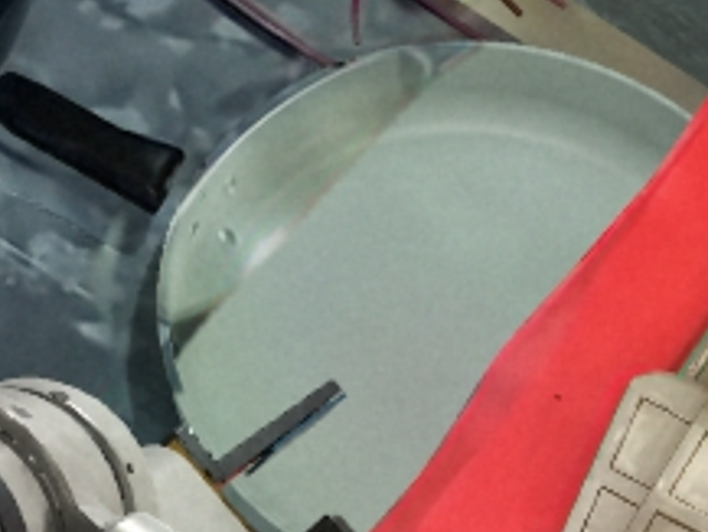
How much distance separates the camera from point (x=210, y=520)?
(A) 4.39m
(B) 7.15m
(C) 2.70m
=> C
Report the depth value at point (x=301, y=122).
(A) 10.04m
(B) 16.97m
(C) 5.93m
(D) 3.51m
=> D
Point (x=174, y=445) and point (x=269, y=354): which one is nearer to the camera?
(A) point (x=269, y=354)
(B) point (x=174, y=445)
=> B
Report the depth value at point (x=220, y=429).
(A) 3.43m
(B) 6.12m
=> A
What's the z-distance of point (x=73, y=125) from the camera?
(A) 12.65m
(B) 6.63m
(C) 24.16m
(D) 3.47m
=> D
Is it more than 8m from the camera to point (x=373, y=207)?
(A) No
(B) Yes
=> A
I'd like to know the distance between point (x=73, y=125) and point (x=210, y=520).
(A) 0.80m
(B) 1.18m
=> A
